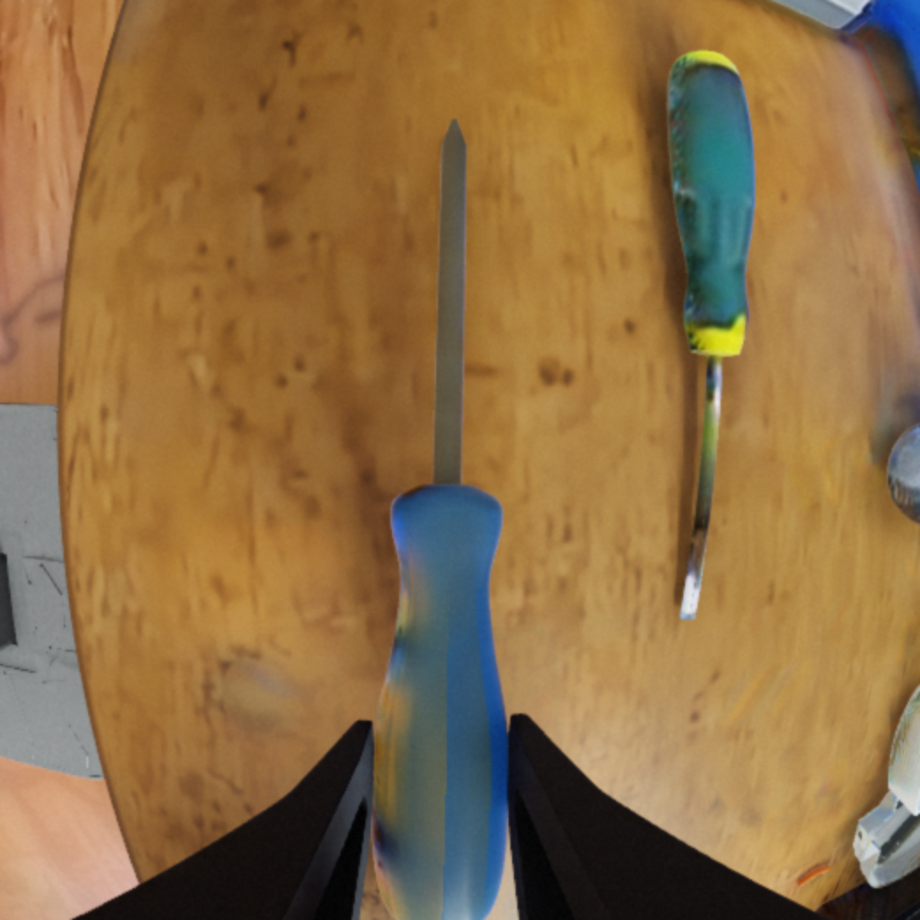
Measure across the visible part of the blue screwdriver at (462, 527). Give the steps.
Real span ≈ 1.9 cm
Edges: (392, 527), (501, 527)
Apparent span = 501 - 392 = 109 px
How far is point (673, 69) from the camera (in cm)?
14.3
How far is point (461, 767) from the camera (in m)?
0.084
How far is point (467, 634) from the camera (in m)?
0.092
